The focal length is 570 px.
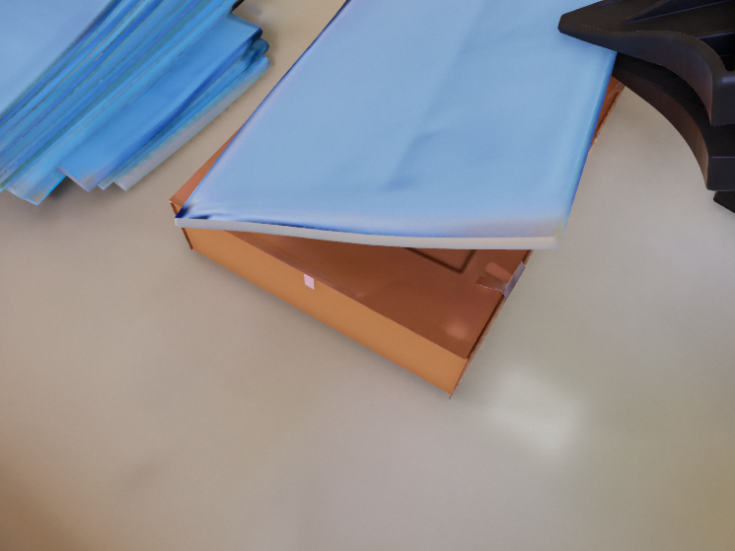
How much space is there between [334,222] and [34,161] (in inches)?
11.59

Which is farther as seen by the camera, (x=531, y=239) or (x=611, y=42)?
(x=611, y=42)

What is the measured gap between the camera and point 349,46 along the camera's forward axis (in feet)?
1.275

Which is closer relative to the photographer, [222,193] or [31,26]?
[222,193]

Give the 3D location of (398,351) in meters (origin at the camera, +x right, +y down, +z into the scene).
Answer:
(0.019, 0.048, 0.359)

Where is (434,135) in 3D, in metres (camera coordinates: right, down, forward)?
(0.033, -0.070, 0.289)

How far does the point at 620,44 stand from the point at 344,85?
0.519ft

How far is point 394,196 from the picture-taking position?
27.2 centimetres

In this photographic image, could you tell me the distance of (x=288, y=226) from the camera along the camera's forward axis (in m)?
0.283

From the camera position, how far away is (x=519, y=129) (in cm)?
26.9

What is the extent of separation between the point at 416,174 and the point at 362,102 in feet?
0.290

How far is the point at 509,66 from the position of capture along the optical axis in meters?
0.303

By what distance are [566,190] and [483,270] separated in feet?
0.377

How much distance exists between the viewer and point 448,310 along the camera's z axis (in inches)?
12.96

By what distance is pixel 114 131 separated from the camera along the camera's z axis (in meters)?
0.455

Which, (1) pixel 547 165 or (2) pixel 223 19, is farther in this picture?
(2) pixel 223 19

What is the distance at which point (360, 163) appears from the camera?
298mm

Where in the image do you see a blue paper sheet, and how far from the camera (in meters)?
[129, 46], 0.444 meters
